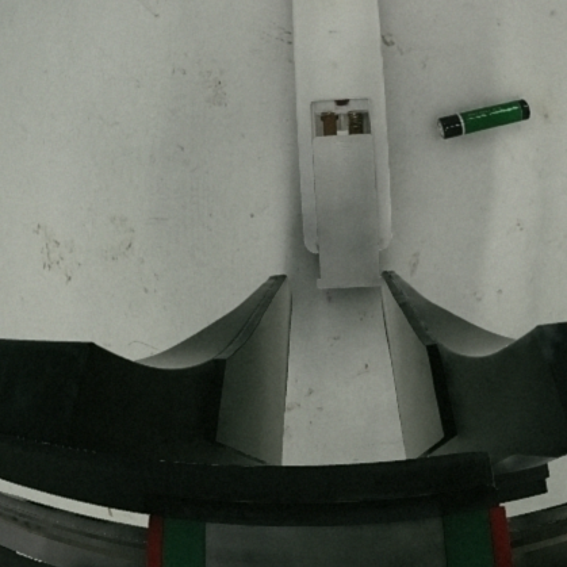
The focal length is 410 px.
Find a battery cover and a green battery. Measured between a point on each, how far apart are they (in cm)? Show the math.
Battery cover: at (349, 215), depth ≈ 16.0 cm
Green battery: at (447, 122), depth ≈ 16.4 cm
Difference in the image plane ≈ 5.8 cm
Depth difference = 16.4 - 16.0 = 0.4 cm
Straight-line distance = √(difference in the image plane² + depth difference²) = √(5.8² + 0.4²) = 5.8 cm
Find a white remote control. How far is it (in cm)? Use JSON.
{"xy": [352, 49], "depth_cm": 14.8}
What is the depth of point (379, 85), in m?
0.150
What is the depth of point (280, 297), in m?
0.132
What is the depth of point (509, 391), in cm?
4.4
